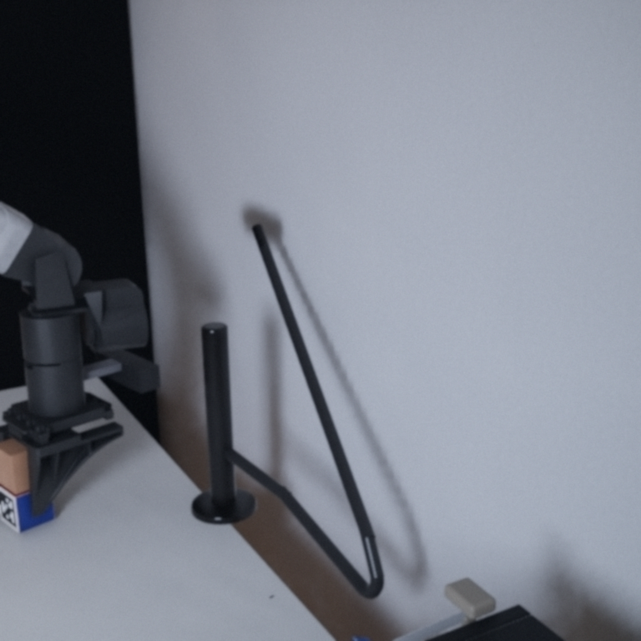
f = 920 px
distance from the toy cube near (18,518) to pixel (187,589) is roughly 21 cm
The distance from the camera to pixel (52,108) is 130 cm.
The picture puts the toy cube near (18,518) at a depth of 93 cm.
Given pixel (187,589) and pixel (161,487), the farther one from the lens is pixel (161,487).
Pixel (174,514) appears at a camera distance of 97 cm.
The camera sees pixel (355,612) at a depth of 100 cm.
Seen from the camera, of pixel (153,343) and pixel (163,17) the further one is pixel (153,343).
